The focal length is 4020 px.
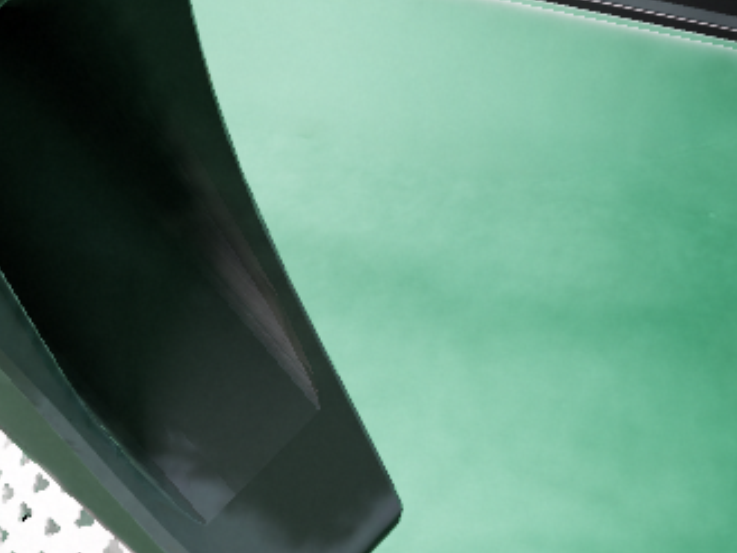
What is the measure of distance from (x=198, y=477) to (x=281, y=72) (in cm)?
36.0

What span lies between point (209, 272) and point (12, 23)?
3.1 cm

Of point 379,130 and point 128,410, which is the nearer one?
point 128,410

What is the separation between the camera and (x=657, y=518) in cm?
64.3

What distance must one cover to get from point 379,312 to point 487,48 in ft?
0.270

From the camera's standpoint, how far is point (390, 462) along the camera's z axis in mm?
653

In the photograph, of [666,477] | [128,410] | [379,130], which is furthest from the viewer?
[379,130]

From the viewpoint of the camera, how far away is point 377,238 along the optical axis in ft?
2.300

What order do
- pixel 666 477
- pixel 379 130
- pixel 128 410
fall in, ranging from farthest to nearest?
pixel 379 130 > pixel 666 477 > pixel 128 410

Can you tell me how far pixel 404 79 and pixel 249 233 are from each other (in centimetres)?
35.2

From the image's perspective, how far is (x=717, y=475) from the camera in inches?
25.63

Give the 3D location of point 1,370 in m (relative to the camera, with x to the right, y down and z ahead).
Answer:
(-0.034, 0.009, 0.372)

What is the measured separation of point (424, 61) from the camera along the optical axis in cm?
74.4

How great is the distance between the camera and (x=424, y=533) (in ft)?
2.096

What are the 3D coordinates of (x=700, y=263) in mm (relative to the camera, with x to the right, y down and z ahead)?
(57, -2, 696)

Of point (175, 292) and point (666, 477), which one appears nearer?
point (175, 292)

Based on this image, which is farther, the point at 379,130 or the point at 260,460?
the point at 379,130

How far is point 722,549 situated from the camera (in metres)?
0.637

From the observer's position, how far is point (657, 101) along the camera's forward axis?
735 millimetres

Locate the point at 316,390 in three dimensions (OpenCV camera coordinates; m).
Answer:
(-0.005, 0.011, 0.394)

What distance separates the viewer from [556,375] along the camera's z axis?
67.1 centimetres

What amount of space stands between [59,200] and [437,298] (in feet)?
1.001

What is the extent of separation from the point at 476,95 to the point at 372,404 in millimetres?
91
